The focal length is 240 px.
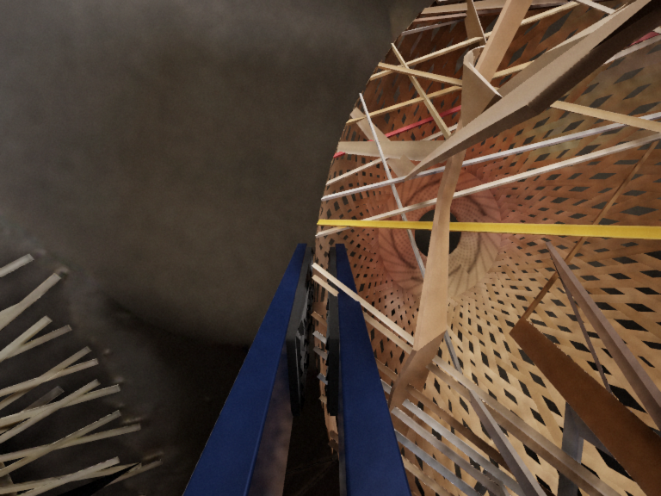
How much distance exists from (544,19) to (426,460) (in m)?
0.181

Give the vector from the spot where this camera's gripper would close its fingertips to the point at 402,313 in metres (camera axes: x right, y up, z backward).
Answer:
(0.057, -0.037, -0.079)

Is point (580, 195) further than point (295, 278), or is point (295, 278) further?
point (580, 195)

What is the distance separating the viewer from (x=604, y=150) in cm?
5.7

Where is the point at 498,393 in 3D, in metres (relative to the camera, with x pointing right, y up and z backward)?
(0.105, -0.091, -0.153)

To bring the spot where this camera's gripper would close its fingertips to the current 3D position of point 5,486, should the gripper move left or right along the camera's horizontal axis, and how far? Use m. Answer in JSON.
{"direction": "left", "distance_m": 0.229}

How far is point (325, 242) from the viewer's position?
12.7cm

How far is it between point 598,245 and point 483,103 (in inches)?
8.21

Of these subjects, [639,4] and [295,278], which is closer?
[639,4]

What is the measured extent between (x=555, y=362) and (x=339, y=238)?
11.6cm

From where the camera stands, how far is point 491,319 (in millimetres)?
184

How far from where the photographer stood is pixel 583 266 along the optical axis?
16.6cm

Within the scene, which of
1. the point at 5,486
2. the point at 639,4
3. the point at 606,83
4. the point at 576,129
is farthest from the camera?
the point at 5,486

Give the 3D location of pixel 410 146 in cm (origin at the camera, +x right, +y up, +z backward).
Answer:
(2.4, 3.0, -7.2)

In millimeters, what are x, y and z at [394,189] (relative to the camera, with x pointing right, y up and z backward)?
(18, 16, -68)

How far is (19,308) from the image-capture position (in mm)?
166

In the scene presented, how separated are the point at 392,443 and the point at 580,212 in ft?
0.713

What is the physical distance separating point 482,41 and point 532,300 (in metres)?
0.178

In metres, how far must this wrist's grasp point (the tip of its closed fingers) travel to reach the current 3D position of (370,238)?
0.085

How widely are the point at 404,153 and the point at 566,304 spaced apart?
181 mm

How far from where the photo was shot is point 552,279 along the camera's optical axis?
5.7 cm

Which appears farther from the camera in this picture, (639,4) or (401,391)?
(401,391)

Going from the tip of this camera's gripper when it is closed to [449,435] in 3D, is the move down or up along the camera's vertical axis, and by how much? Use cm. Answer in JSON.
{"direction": "down", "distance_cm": 2.9}

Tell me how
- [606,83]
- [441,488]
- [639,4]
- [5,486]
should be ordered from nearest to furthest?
[639,4], [441,488], [606,83], [5,486]

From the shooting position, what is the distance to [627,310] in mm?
145

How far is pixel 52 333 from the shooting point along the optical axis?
0.171 m

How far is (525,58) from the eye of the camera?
0.431ft
